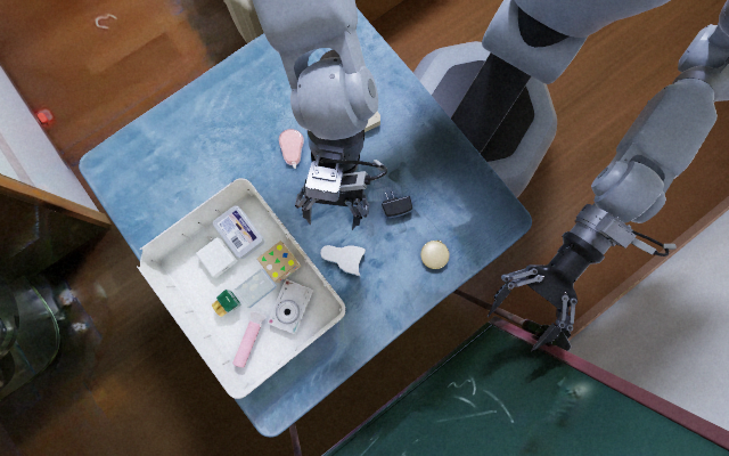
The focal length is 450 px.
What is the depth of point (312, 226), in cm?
90.4
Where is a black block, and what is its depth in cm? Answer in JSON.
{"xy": [406, 205], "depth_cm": 89.4}
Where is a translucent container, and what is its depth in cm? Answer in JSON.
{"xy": [262, 284], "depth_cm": 85.0}
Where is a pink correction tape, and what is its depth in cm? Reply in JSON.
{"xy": [292, 143], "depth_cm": 91.6}
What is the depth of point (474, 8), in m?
1.784
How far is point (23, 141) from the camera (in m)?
1.383
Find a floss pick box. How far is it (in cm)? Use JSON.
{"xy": [243, 234], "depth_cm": 86.1}
